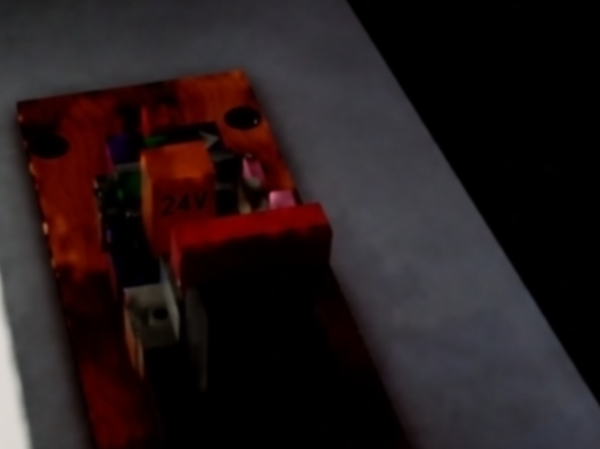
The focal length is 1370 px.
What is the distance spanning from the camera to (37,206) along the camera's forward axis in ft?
2.15

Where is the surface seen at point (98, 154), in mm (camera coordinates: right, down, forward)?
(-100, -35, 672)

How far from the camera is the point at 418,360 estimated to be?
598mm

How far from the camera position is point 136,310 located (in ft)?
1.85

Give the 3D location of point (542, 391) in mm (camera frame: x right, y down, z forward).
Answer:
(102, 71, 590)

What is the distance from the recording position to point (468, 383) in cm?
59.1

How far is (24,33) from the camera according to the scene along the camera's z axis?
0.76m

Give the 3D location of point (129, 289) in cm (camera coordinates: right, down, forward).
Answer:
(-7.2, 2.7, 57.1)

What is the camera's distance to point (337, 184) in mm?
679

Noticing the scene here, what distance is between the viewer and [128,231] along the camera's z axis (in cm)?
59.7

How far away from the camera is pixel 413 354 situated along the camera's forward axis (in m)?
0.60

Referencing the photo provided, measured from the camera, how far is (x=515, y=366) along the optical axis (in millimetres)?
600

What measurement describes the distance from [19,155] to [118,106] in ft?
0.19

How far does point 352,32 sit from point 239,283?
0.31 meters
